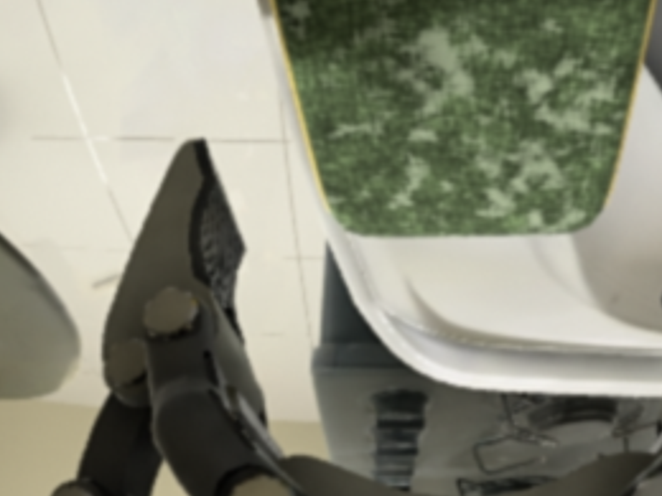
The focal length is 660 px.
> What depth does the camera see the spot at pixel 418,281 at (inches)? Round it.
9 inches.
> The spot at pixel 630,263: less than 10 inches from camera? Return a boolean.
True
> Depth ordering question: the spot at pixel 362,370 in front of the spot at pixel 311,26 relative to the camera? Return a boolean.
False
